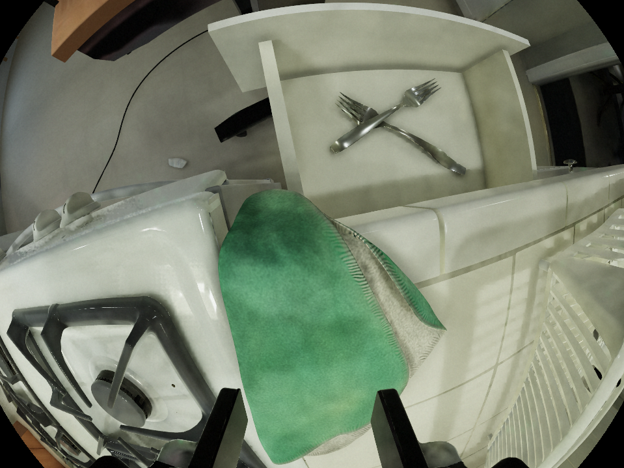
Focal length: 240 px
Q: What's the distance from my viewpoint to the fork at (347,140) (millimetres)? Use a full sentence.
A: Along the camera's viewing axis, the fork at (347,140) is 281 mm out.
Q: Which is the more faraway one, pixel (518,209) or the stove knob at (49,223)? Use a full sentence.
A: Between pixel (518,209) and the stove knob at (49,223), the more distant from the lens is the stove knob at (49,223).
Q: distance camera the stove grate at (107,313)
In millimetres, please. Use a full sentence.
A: Along the camera's viewing axis, the stove grate at (107,313) is 117 mm out.
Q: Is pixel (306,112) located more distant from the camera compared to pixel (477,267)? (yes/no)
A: yes
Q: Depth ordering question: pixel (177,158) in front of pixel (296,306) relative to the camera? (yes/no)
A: no
